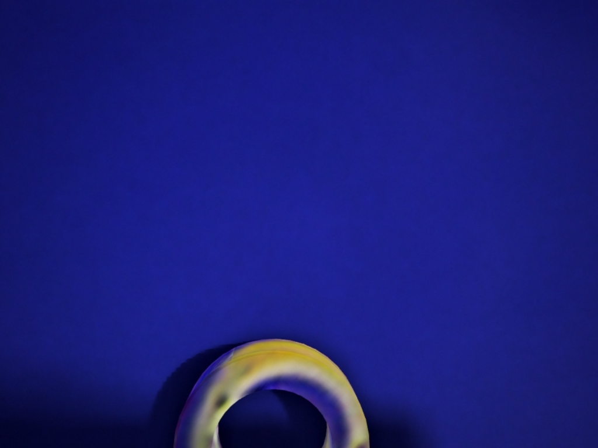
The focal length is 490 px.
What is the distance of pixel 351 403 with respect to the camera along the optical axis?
0.340ft

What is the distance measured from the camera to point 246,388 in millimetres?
103

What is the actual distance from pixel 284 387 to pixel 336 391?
0.037 ft

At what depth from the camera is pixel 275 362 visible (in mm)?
103

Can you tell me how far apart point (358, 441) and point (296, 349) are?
0.076ft

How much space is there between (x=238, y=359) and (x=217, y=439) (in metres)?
0.024

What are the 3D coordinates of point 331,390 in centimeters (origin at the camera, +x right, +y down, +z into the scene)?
(0.7, 3.5, 10.4)

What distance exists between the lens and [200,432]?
102mm

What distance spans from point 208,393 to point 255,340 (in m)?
0.017

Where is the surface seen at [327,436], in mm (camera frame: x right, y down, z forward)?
(7, 49, 113)

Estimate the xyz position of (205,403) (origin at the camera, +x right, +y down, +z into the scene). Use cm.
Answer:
(-2.0, 3.8, 10.2)

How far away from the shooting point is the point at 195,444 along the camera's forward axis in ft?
0.335

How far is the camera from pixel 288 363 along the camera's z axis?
0.338 ft

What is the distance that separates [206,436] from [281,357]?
0.023 meters

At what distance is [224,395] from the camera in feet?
0.336

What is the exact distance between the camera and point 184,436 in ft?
0.335

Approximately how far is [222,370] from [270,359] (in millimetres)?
10

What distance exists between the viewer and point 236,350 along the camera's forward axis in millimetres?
110
